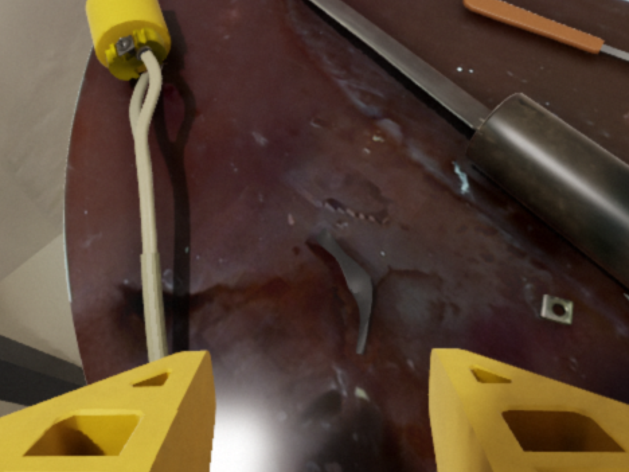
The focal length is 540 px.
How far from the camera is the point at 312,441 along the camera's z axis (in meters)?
0.17

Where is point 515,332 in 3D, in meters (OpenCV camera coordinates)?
(0.062, 0.028, 0.181)

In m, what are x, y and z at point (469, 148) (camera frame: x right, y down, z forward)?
(0.053, -0.032, 0.185)

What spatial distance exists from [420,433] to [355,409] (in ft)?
0.06

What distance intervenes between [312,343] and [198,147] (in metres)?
0.09

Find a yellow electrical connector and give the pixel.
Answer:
(121, 8)

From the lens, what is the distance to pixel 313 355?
182 millimetres

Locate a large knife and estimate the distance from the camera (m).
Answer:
(557, 172), 0.169 m

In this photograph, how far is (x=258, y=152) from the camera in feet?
0.69

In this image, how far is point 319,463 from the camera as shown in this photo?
0.563 feet

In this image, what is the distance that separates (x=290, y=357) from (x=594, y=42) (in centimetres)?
17.2

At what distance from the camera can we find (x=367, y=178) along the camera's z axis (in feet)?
0.67

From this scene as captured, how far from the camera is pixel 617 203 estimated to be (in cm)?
16.2

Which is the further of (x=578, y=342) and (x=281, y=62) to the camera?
(x=281, y=62)

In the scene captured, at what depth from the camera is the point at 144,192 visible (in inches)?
6.98

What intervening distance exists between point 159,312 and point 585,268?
13.9 centimetres

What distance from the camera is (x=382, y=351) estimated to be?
0.18 meters
